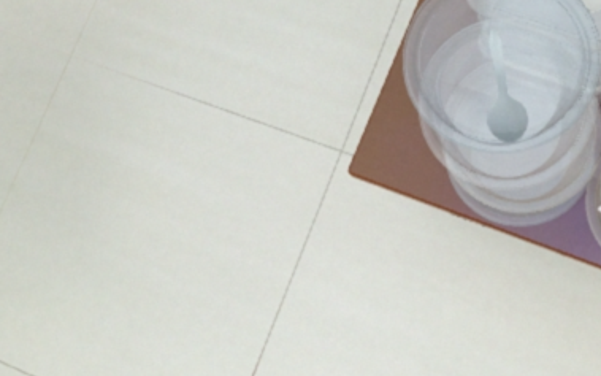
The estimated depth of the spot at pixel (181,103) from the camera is 46 inches.
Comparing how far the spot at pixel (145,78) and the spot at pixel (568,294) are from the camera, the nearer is the spot at pixel (568,294).
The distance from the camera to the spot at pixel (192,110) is 46 inches.
